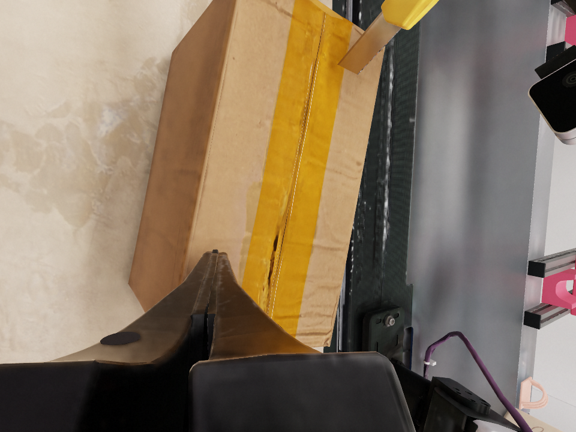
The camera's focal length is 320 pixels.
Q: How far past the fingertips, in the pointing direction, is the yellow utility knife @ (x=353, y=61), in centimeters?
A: 8.8 cm forward.
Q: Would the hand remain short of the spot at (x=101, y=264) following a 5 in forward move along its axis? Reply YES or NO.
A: NO.
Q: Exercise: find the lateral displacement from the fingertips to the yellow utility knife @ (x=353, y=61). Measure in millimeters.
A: Looks like 75 mm to the right.
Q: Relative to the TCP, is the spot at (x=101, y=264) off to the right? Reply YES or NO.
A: NO.
